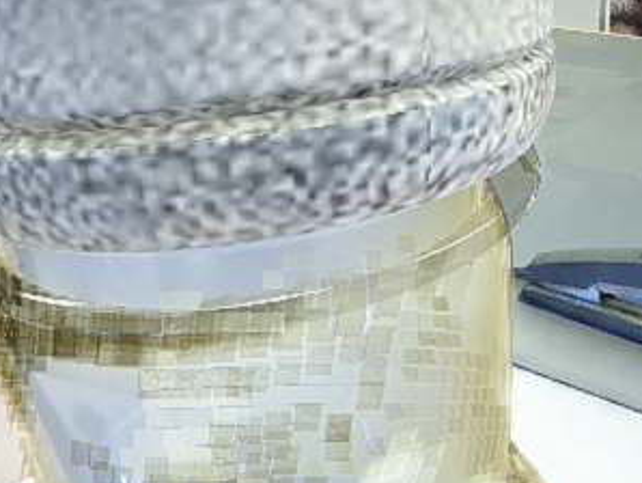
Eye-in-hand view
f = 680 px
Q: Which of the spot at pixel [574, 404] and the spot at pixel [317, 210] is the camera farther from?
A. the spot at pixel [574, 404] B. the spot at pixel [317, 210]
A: A.
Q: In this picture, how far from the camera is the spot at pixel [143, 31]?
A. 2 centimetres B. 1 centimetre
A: A.
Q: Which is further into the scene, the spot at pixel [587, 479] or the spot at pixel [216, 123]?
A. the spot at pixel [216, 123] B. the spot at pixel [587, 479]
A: B.
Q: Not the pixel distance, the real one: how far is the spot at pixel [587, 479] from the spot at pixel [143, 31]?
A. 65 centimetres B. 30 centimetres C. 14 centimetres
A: B.
